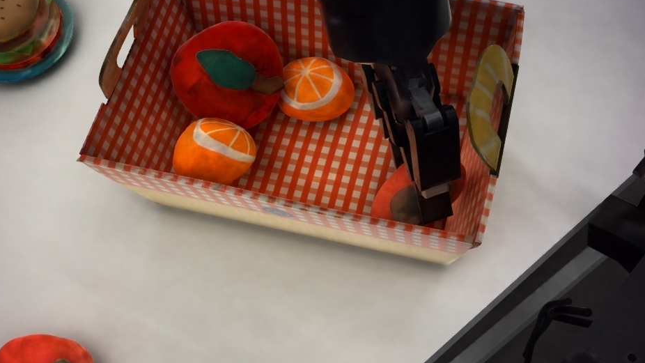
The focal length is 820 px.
The depth of the toy orange seen at (x=200, y=145) is 57.1 centimetres.
Seen from the camera, the toy food seen at (x=36, y=22) lies at a depth of 65.7 centimetres.
Depth-wise, of the spot at pixel (x=478, y=348) and the spot at pixel (x=40, y=79), the nearer is the spot at pixel (x=40, y=79).
The spot at pixel (x=577, y=191) and the toy food seen at (x=36, y=22) sit about 43.9 centimetres from each other.
The z-distance from the camera to the spot at pixel (x=577, y=191) is 59.8 centimetres.
The distance from the camera to the spot at pixel (x=232, y=267) is 59.3 centimetres.
The camera sees the spot at pixel (x=244, y=125) at a depth of 59.7 centimetres.
